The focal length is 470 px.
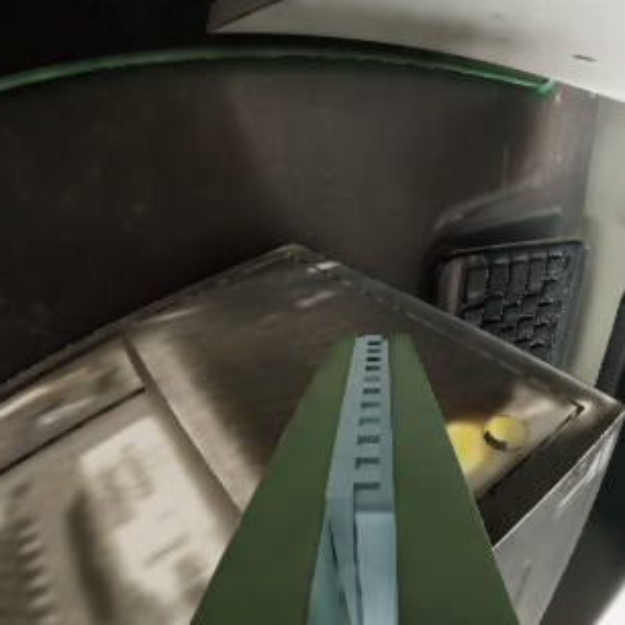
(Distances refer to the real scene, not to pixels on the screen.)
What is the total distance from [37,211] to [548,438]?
190 millimetres

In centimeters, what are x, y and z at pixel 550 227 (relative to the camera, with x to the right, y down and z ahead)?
(19.7, -7.7, 36.0)

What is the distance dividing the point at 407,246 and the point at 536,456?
19.7 centimetres

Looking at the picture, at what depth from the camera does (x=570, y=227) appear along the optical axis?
1.245ft

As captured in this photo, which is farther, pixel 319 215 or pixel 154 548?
pixel 319 215

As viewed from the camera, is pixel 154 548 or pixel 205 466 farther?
pixel 205 466

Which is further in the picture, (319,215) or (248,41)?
(319,215)

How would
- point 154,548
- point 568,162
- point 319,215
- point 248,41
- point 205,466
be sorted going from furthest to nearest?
point 568,162, point 319,215, point 248,41, point 205,466, point 154,548

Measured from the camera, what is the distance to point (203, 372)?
0.492 ft

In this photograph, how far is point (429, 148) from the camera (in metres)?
0.259

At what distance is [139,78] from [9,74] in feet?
0.172

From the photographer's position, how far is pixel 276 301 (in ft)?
0.599

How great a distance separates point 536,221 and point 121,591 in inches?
14.41

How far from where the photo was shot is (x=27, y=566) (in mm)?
95

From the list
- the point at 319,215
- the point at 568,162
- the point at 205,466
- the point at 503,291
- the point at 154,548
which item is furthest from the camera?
the point at 568,162

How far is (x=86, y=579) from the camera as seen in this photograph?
0.298 feet

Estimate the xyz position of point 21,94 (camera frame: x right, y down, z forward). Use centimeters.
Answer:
(-11.0, -8.4, 14.3)

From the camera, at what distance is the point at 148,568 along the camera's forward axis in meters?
0.092

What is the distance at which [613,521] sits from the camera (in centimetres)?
32.8

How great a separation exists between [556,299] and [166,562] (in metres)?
0.338

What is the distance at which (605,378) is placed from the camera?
31.6 cm

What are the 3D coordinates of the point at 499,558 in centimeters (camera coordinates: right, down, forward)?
(3.8, 5.1, 8.3)

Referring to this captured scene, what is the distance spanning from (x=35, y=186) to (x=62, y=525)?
12.3 cm
